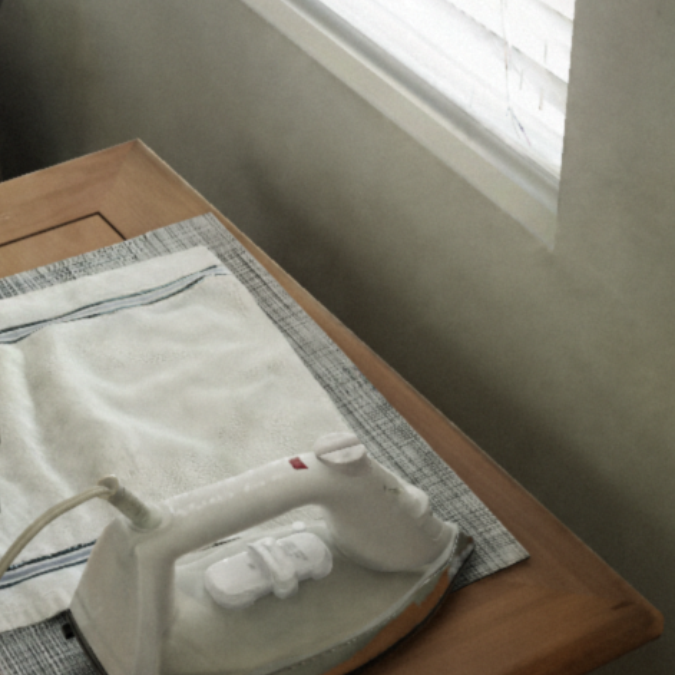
Q1. Is the distance from the camera to the white clothes iron @ column 132, row 599 smaller than the distance from the camera to point column 168, row 283? (yes/no)
A1. yes

Q2. How far from the camera would you say the white power cord @ column 102, row 489 is? Reply in plain English.
A2. Looks like 3.7 feet.

Q3. Is point column 450, row 447 less than 2.2 feet away from where the picture was taken? (yes/no)
A3. no

Q4. Say whether point column 3, row 164 is located less than 4 feet from the camera that shot this. (yes/no)
A4. no

